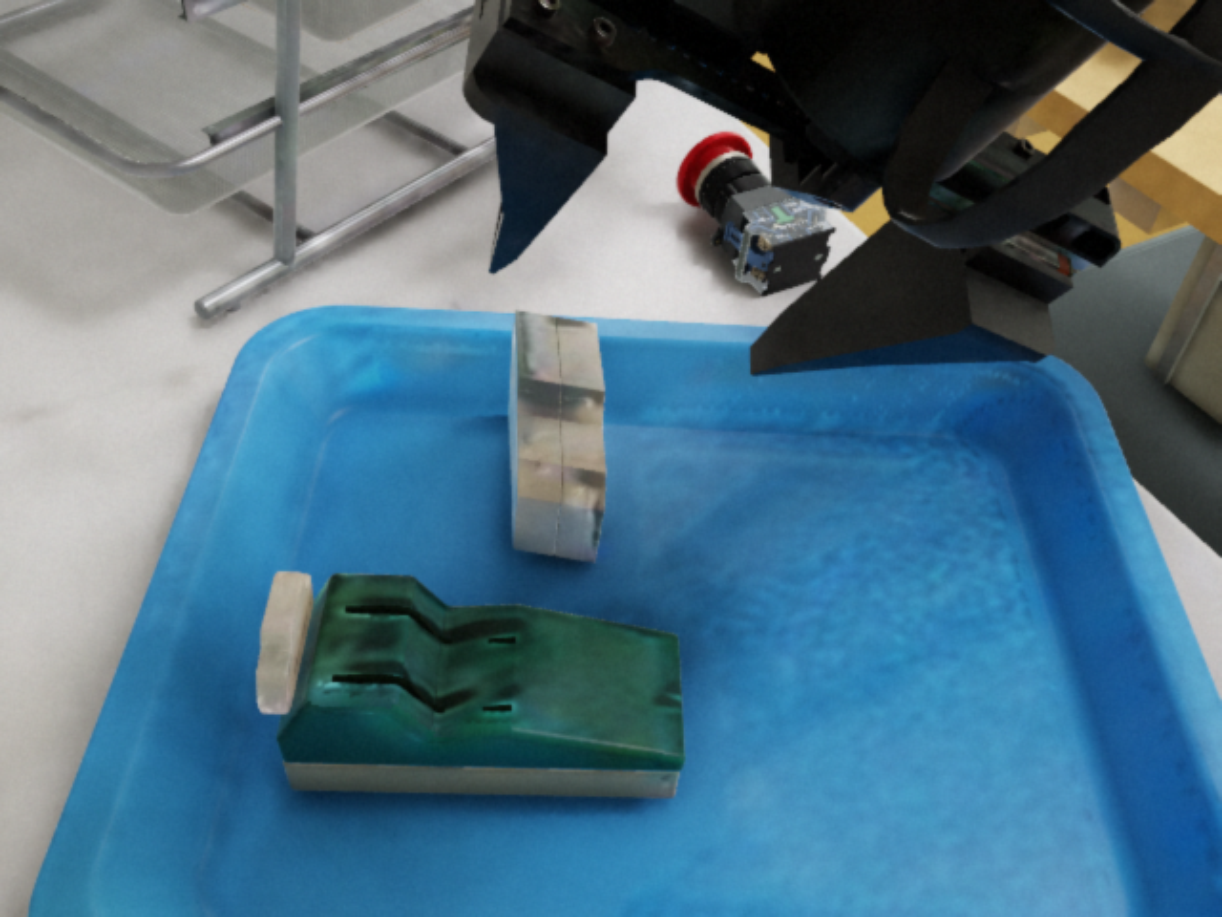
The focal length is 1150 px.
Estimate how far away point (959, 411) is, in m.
0.437
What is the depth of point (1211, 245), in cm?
106.6
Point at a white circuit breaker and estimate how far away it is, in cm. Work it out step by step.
Position in the image: (554, 358)
Opposite edges: (554, 317), (559, 557)
Size in the image = √((559 - 554)² + (557 - 317)²) = 240 px
Real size ≈ 8.1 cm
Depth = focal length · real size / size in the image = 1150 · 8.1 / 240 = 38.8 cm
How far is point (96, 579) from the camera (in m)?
0.376
